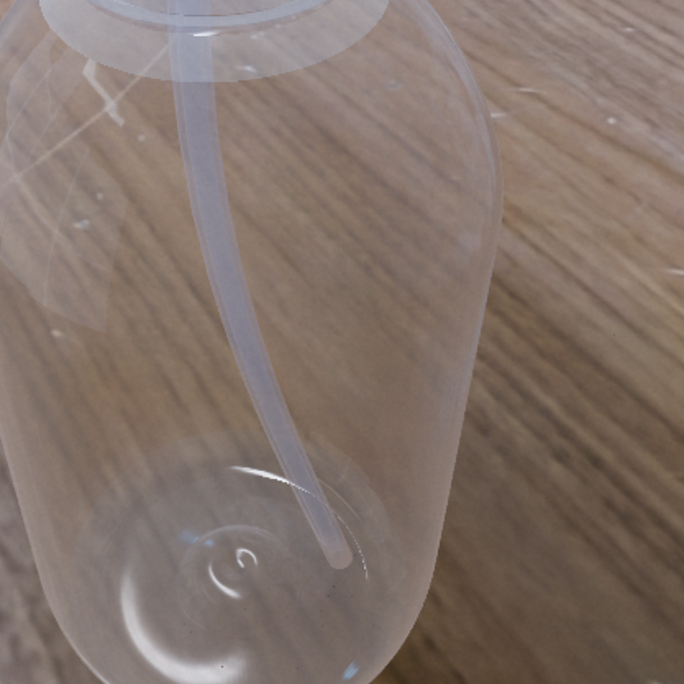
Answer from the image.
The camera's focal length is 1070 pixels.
**Which one is less deep in the scene, point (461,445) or the spray bottle at (187,437)?**
spray bottle at (187,437)

**From this vantage point, how far off is point (568,186) (inches)? A rough figure will do. Number only.**
10

**Is point (655,23) out past 5.1 in from the camera?**
yes

**Which is farther from the spot the photo was taken from, point (566,392) or point (584,146)?**
point (584,146)

**Distance, point (566,392) to the spray bottle at (187,437) (inches)? A rough figure will do. Number only.**
5

**Does point (533,661) lie beyond 17 in of the camera?**
no

